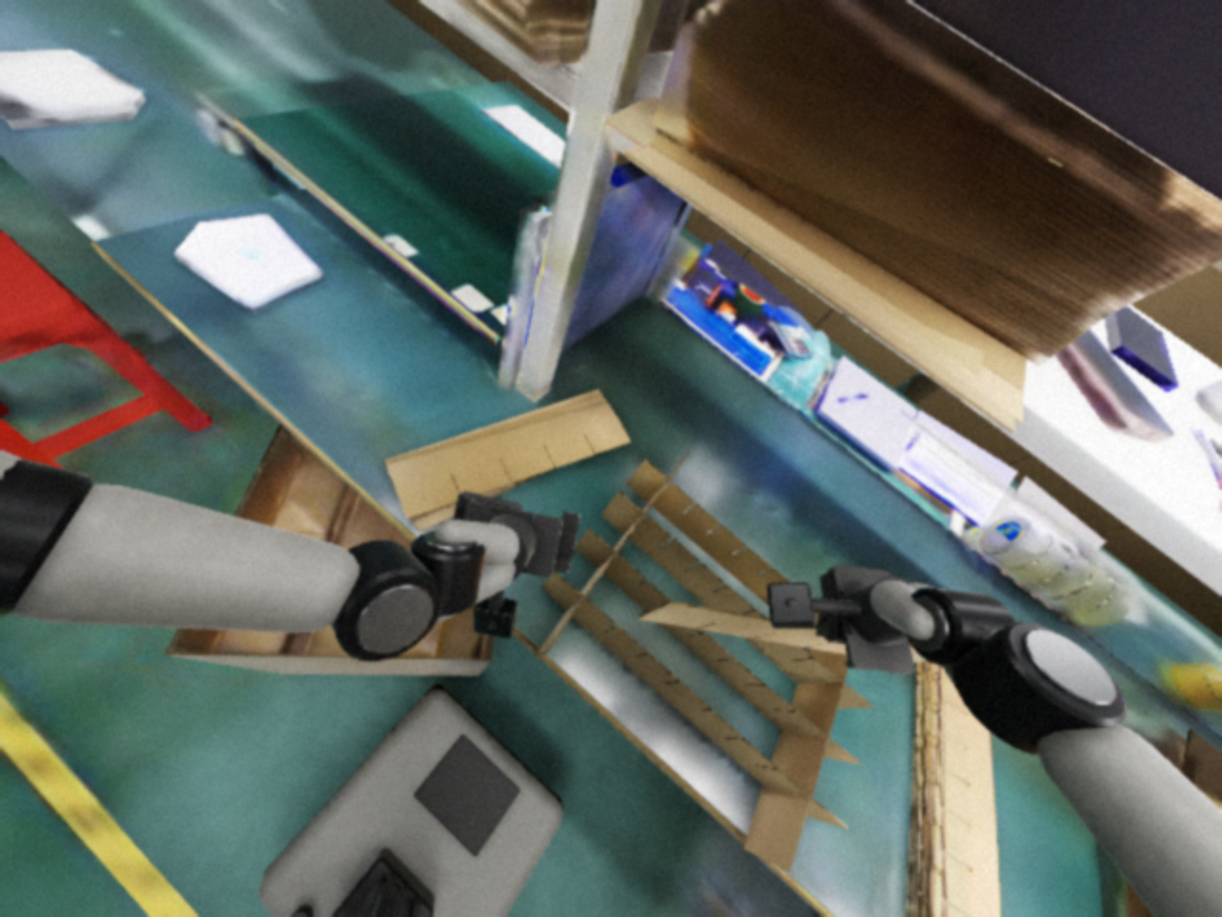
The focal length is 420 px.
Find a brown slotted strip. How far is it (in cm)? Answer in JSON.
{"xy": [434, 482], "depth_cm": 68.2}
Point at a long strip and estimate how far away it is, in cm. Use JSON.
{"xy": [974, 853], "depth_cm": 64.4}
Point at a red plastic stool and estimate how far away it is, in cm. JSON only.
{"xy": [44, 316], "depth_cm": 95.8}
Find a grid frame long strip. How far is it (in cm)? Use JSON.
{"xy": [755, 690], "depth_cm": 64.8}
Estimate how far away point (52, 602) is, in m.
0.171
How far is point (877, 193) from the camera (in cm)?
37.3
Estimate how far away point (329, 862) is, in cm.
89.4
